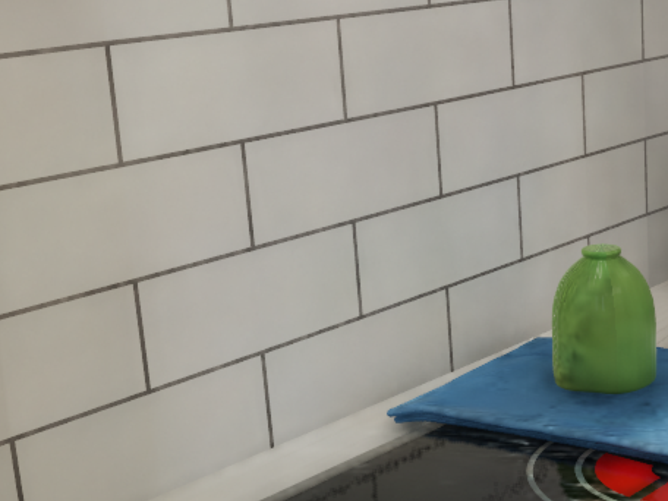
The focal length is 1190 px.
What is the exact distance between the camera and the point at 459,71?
47.1 cm

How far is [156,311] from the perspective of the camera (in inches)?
15.02

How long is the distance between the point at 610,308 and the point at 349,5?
0.14m

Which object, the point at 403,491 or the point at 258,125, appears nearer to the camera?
the point at 403,491

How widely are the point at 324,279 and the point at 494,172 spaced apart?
0.335 ft

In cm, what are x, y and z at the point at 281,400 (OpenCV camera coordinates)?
(-1.9, 5.4, 42.4)

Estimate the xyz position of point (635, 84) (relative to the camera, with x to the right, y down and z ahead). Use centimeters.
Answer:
(14.0, -7.7, 55.8)

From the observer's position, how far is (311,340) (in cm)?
43.1

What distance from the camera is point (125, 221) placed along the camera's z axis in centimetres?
37.0

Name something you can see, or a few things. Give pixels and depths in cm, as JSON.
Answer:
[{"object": "blue cloth", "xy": [661, 415], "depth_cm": 39.9}]

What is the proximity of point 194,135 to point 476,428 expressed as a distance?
14.1cm

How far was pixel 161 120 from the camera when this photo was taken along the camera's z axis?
37.5cm

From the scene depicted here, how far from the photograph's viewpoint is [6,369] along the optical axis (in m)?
0.35

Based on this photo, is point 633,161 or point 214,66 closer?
point 214,66

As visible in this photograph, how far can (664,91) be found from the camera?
1.892 ft

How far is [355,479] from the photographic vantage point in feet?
1.25

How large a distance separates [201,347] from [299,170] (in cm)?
7.2

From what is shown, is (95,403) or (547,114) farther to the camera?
(547,114)
